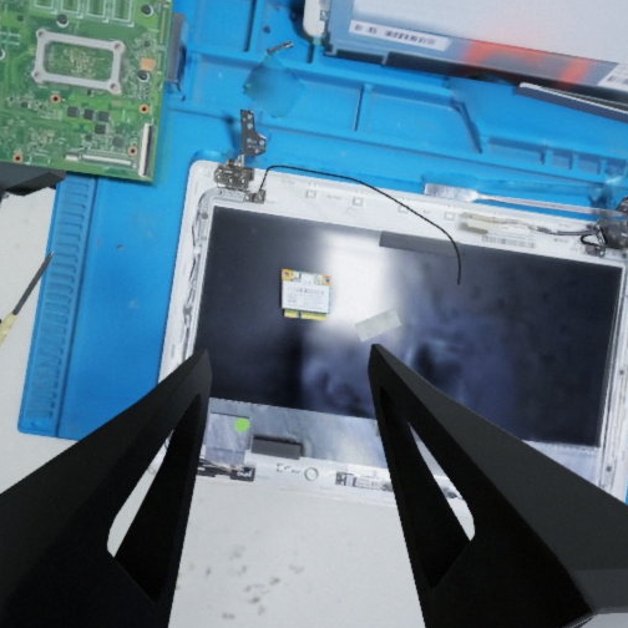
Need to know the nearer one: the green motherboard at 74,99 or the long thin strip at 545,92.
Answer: The green motherboard
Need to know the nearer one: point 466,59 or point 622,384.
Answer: Point 466,59
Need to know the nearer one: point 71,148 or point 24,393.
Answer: Point 71,148
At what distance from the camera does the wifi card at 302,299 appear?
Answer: Approximately 7.4 inches
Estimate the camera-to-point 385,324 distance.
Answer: Approximately 7.8 inches
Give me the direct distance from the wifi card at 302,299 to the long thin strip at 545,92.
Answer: Approximately 8.0 inches
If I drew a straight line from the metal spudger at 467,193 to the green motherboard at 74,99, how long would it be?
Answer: Approximately 9.5 inches
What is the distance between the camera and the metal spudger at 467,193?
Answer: Approximately 7.7 inches
